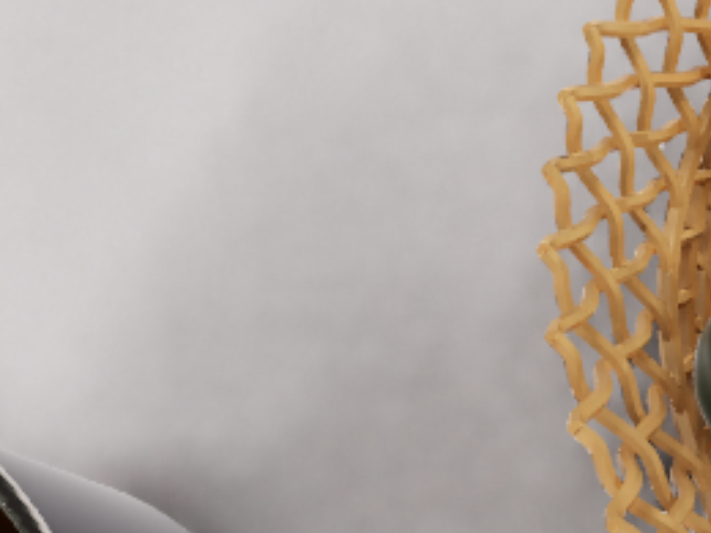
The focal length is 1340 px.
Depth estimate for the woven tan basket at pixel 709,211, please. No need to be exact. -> 25 centimeters
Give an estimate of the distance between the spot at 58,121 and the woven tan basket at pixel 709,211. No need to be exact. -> 18 centimeters
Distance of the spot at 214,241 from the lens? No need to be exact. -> 33 centimeters
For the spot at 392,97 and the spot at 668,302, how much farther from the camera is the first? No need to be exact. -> 8 centimeters
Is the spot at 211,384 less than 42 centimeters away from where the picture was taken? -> yes
